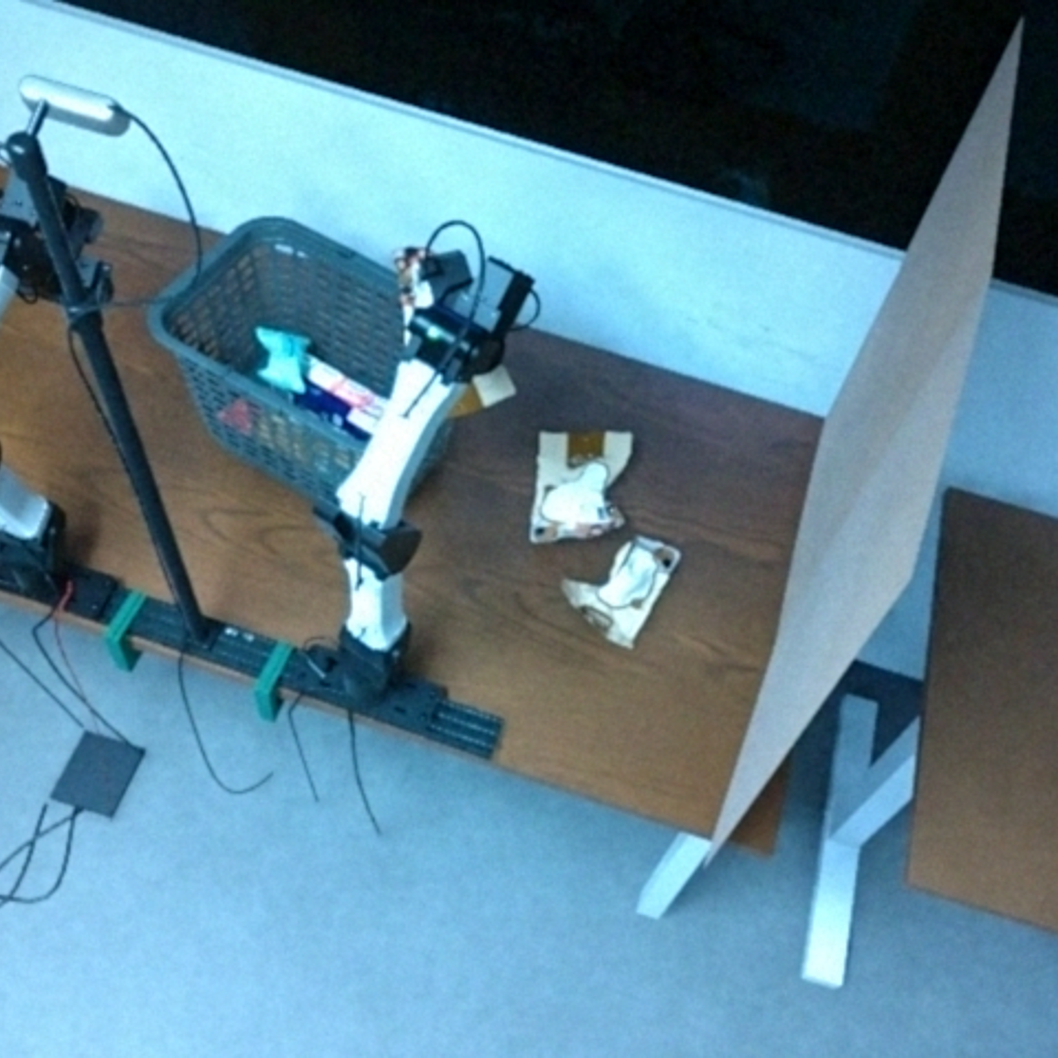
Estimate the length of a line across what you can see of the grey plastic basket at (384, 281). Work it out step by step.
Real size ≈ 36.3 cm
Opposite edges: (221, 445), (337, 241)
Apparent size = sqrt((337 - 221)^2 + (445 - 241)^2) = 235 px
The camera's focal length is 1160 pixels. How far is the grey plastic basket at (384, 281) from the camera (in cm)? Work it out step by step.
Distance = focal length * real size / apparent size = 1160 * 36.3 / 235 = 179.2 cm
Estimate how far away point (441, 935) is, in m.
2.21
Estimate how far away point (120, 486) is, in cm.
180.5
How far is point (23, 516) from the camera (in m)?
1.50
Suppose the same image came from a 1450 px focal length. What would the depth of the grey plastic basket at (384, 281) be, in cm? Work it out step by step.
Distance = focal length * real size / apparent size = 1450 * 36.3 / 235 = 224.0 cm
